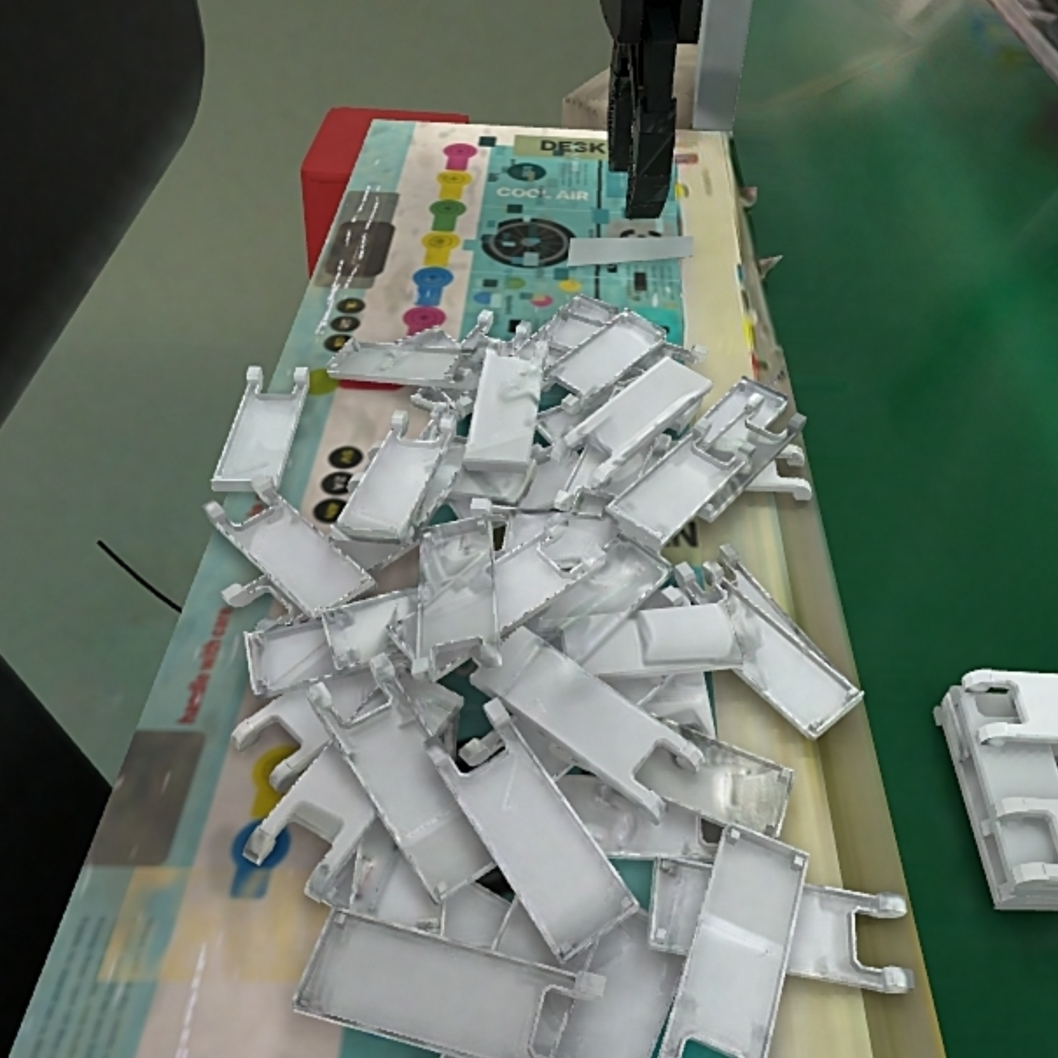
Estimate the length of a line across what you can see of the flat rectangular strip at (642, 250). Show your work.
Real size ≈ 10.1 cm
Endpoints: (568, 252), (692, 250)
Size in the image = √((692 − 568)² + (252 − 250)²) = 124 px
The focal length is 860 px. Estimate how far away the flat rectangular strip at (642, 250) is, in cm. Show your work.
Distance = focal length × real size ÷ size in the image = 860 × 10.1 ÷ 124 = 70.0 cm
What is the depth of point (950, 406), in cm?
62.9
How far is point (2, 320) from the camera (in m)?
0.118
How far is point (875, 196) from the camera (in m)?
0.829
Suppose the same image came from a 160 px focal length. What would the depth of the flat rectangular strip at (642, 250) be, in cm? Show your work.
Distance = focal length × real size ÷ size in the image = 160 × 10.1 ÷ 124 = 13.0 cm
